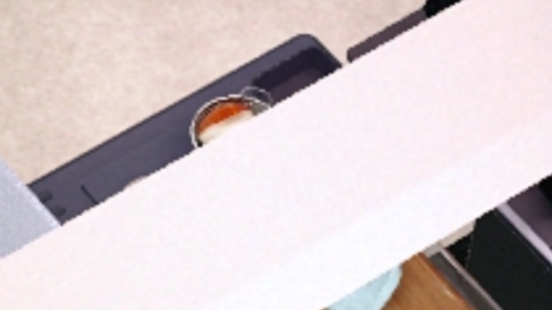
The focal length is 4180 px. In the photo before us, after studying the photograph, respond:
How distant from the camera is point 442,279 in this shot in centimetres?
444.8

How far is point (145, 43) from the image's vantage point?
5.49 m

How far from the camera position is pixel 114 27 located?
5.50 metres

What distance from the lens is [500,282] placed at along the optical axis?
4886 mm

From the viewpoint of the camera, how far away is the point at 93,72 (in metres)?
5.46

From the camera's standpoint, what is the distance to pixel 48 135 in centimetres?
538.7

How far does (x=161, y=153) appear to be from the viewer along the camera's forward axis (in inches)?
175.76

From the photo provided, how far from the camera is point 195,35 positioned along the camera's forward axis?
5506 mm

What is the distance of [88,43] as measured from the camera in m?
5.48
